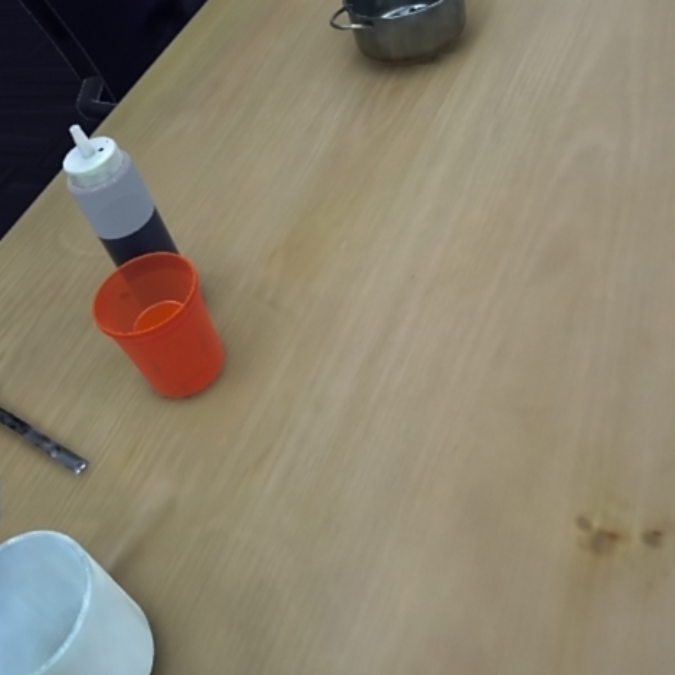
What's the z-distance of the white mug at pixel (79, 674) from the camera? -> Somewhere near 369 mm.
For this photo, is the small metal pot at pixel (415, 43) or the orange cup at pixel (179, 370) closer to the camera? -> The orange cup, by the look of it.
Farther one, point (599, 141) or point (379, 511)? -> Point (599, 141) lies farther out.
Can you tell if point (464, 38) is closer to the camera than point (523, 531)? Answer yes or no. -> no
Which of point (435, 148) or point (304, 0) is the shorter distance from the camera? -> Pretty sure it's point (435, 148).
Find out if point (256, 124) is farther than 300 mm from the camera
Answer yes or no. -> yes
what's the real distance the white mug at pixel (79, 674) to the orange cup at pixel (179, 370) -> Straight line: 210 mm.
